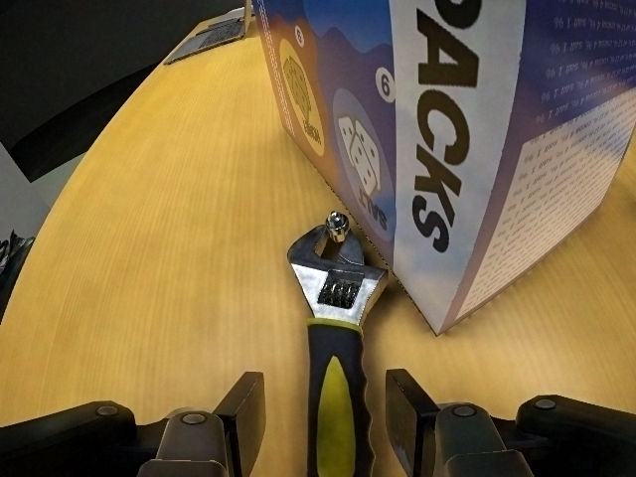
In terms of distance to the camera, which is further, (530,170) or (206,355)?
(206,355)

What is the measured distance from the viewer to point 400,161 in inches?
4.16

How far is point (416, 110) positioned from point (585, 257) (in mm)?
157

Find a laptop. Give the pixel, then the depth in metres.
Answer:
(182, 52), 0.677 metres

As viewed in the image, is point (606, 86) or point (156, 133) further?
point (156, 133)

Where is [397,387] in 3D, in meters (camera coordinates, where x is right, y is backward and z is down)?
(0.023, -0.081, 0.042)

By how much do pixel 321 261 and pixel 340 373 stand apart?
6.1 centimetres

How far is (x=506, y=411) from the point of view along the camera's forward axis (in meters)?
0.107

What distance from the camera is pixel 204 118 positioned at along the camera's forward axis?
348 millimetres

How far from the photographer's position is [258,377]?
90 millimetres

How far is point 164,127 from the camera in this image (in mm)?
362

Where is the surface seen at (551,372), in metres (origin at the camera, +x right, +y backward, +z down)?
(0.112, -0.112, 0.064)

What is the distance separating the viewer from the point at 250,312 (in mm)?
166

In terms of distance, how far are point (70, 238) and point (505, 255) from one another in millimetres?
355

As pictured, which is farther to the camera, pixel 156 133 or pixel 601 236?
pixel 156 133

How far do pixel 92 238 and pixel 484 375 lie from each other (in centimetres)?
31.7

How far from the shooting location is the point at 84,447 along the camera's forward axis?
38 millimetres

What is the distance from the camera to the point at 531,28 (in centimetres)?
3.7
